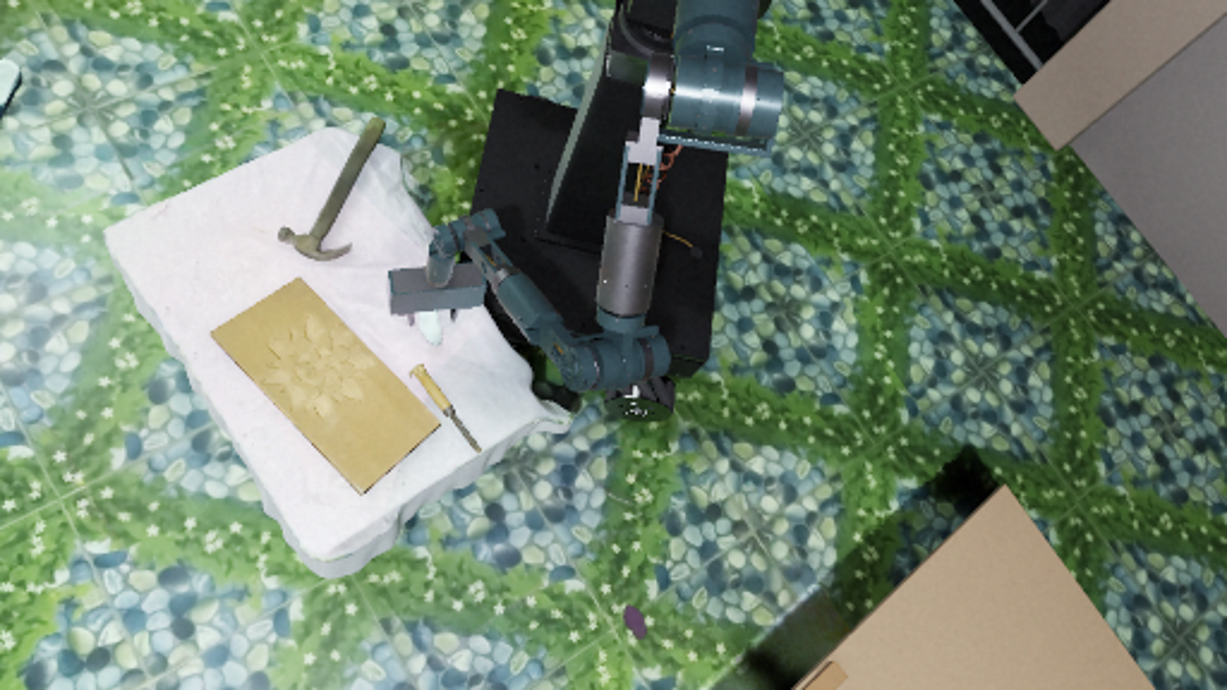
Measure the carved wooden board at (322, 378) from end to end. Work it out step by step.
Physical size ≈ 36.5 cm
Edge pixels: (251, 304), (402, 460)
Size in the image = √((402 - 251)² + (460 - 304)²) = 217 px
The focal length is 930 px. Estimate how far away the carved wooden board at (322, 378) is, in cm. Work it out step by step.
Depth = focal length · physical size / size in the image = 930 · 36.5 / 217 = 156.4 cm
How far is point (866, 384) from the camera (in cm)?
235.7
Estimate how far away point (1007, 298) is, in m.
2.569
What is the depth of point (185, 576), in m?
1.819
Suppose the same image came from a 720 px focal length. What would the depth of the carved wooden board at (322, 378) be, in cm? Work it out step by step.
Depth = focal length · physical size / size in the image = 720 · 36.5 / 217 = 121.1 cm
